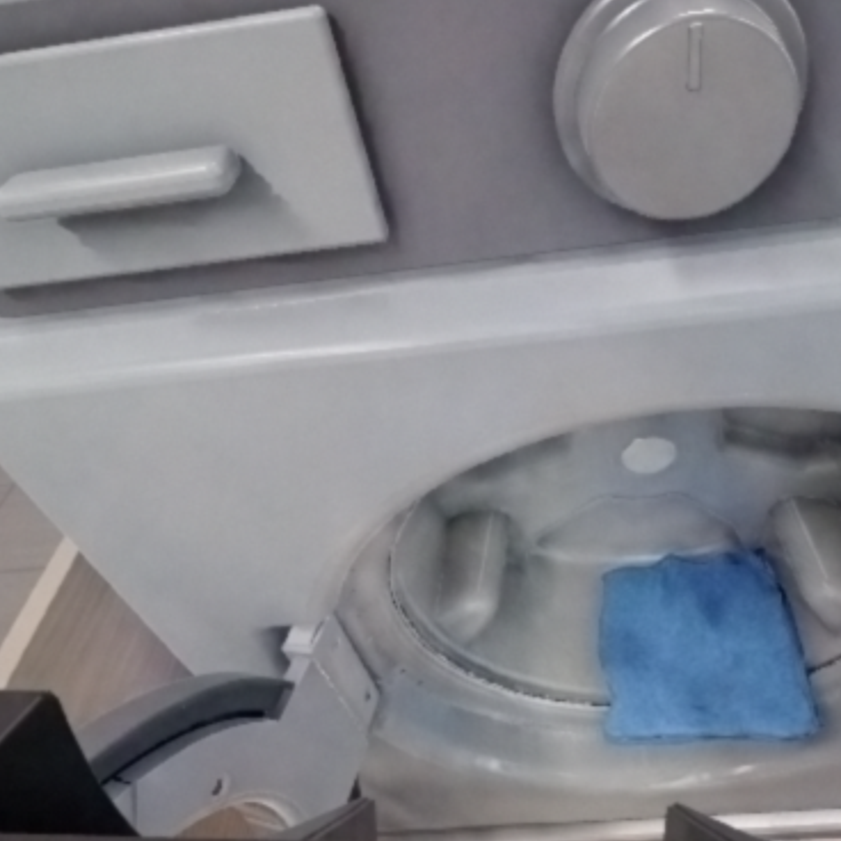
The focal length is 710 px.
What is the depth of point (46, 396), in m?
0.178
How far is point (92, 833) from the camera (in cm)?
5.4
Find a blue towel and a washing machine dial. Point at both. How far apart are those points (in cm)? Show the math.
Blue towel: pixel (689, 625), depth ≈ 37.5 cm
Washing machine dial: pixel (689, 126), depth ≈ 13.0 cm
Offset across the image ≈ 18.5 cm
Depth offset = 37.5 − 13.0 = 24.5 cm
Total distance = √(offset across the image² + depth offset²) = √(18.5² + 24.5²) = 30.7 cm
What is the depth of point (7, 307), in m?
0.178
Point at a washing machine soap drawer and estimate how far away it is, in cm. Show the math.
Position in the image: (273, 138)
Opposite edges: (91, 41), (127, 274)
Size in pixels = √((127 − 91)² + (274 − 41)²) = 236 px
Real size ≈ 5.1 cm
Distance from the camera = focal length × real size ÷ size in pixels = 710 × 5.1 ÷ 236 = 15.3 cm
